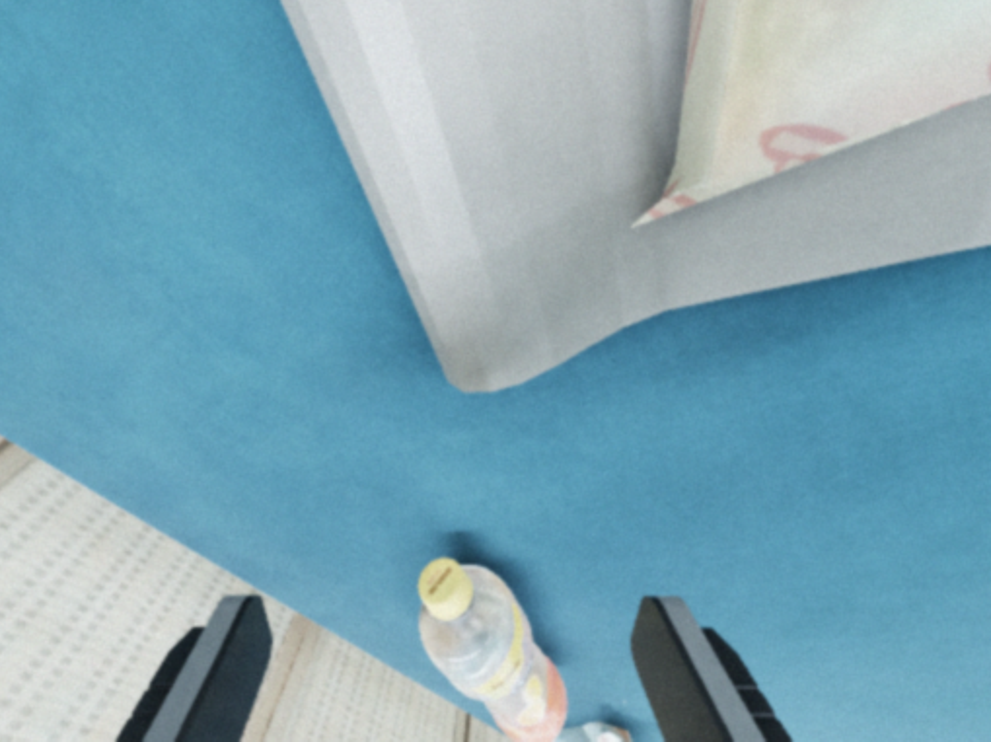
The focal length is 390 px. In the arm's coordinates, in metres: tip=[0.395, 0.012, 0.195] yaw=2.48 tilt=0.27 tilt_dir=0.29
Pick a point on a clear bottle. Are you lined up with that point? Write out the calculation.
Clear bottle: pixel (520, 692)
Going straight down, the gripper lands at: (484, 354)
Gap right in the image ≈ 0.044 m
Gap up in the image ≈ -0.250 m
Image right, in the arm's axes = (cos(yaw), sin(yaw)) = (cos(2.48), sin(2.48)) = (-0.789, 0.614)
Image up, in the arm's axes = (-sin(yaw), cos(yaw)) = (-0.614, -0.789)
Move = gap right × image right + gap up × image up = 0.044 × (-0.789, 0.614) + (-0.250) × (-0.614, -0.789) = (0.119, 0.224) m
Goal = tip + move = (0.395, 0.012) + (0.119, 0.224) = (0.514, 0.236) m
Distance to move = √(0.119² + 0.224²) = 0.254 m
Lined up (within 0.02 m)? 0.254 ≥ 0.02, so no
